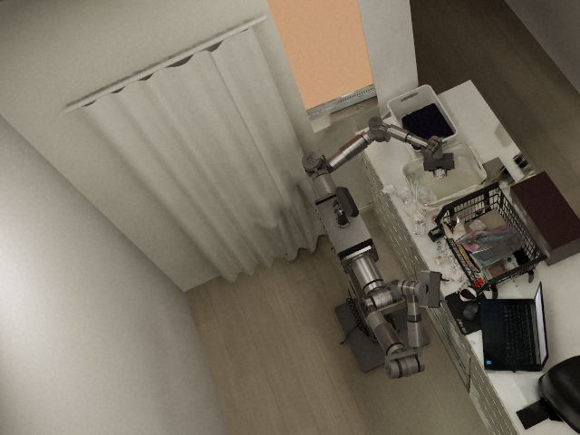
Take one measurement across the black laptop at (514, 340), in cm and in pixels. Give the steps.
True size ≈ 34.0 cm
Edge pixels: (511, 299), (517, 371)
Apparent size = √((517 − 511)² + (371 − 299)²) = 72 px
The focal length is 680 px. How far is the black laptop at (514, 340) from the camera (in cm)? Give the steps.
Distance = focal length × true size ÷ apparent size = 680 × 34.0 ÷ 72 = 321.1 cm
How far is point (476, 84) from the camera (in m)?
5.164
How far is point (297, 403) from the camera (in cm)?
438.8
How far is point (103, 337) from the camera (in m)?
3.015
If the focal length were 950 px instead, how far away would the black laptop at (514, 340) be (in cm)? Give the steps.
Distance = focal length × true size ÷ apparent size = 950 × 34.0 ÷ 72 = 448.6 cm
